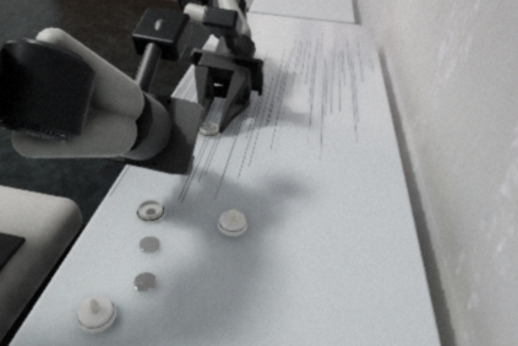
How much distance separates the camera from the knobbed off-white disc @ 233,222 (centimetres)?
40.5

Can I get the width of the knobbed off-white disc @ 233,222 (centimetres)?
2.9

